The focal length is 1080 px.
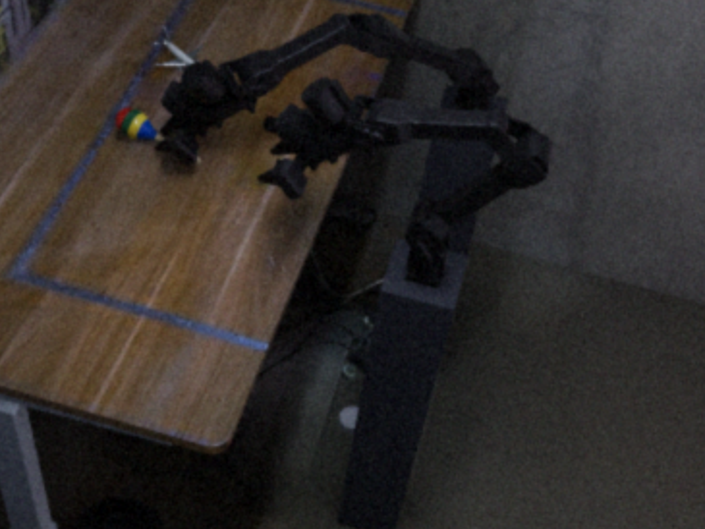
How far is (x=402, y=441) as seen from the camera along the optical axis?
2285mm

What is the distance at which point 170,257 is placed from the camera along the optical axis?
1.963m

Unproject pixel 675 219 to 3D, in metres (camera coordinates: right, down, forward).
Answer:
(0.912, -0.129, 3.027)

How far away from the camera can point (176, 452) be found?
2.691 m

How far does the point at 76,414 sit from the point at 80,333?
6.02 inches

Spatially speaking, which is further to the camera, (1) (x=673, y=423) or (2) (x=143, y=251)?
(1) (x=673, y=423)

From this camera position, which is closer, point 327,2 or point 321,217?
point 321,217

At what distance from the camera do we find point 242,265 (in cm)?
196.8

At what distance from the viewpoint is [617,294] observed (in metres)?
3.205

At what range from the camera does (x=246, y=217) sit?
2.051m

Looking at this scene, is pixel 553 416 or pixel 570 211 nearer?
pixel 553 416

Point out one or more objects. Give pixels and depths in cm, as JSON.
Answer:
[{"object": "maraca", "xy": [124, 124], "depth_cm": 212.5}]

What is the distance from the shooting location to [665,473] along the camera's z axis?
2791 millimetres

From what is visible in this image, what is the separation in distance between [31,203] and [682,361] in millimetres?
1893

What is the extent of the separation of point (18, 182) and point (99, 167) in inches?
5.97

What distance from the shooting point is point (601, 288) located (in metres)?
3.215

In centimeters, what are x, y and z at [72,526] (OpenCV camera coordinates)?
(-65.4, 61.1, 253.1)

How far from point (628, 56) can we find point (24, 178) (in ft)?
4.963
